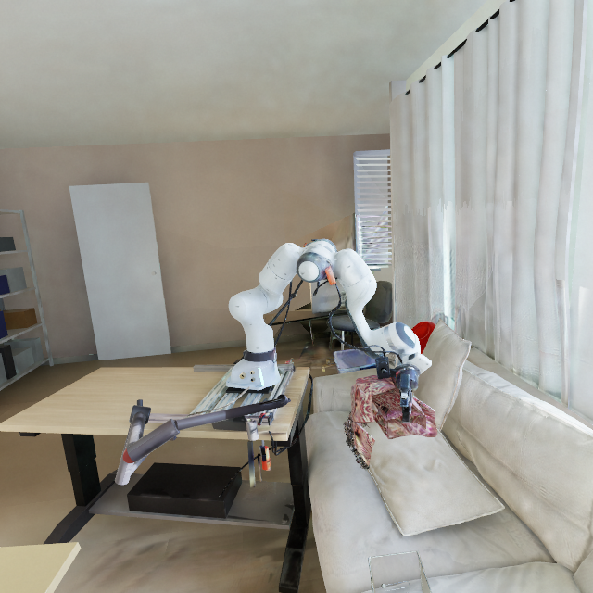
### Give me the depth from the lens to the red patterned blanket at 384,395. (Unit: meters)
About 1.40 metres.

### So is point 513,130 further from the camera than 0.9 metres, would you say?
yes

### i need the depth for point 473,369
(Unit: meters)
I'd say 1.60 metres.

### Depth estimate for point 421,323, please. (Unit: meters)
Depth: 2.07 metres.

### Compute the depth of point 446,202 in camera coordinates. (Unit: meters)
About 2.11 metres from the camera.

